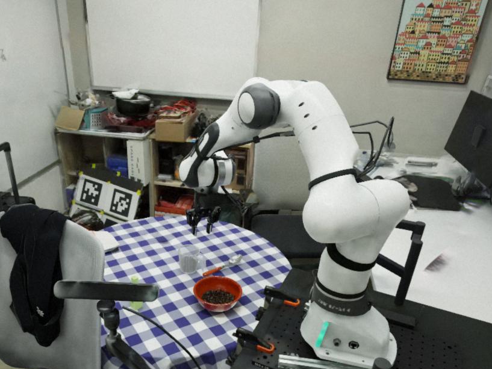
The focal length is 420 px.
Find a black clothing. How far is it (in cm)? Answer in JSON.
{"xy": [25, 280], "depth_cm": 120.7}
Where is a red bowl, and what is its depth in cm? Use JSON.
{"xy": [213, 282], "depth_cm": 147.0}
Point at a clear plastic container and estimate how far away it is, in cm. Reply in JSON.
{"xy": [185, 262], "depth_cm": 154.6}
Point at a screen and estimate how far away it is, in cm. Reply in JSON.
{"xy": [487, 130], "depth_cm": 213.8}
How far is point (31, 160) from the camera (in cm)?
278.4
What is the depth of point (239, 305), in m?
1.42
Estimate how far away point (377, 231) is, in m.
0.86
